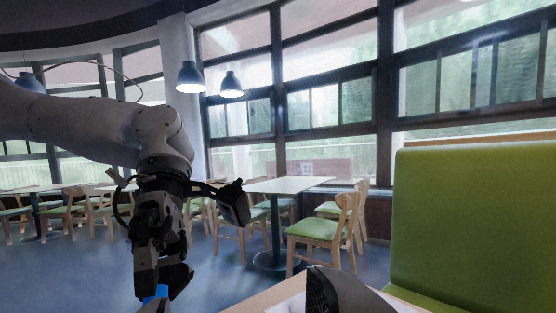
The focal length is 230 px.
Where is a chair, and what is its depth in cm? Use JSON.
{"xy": [326, 233], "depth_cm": 169.1}
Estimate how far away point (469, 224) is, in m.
0.778
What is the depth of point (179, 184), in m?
0.332
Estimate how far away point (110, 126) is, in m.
0.350
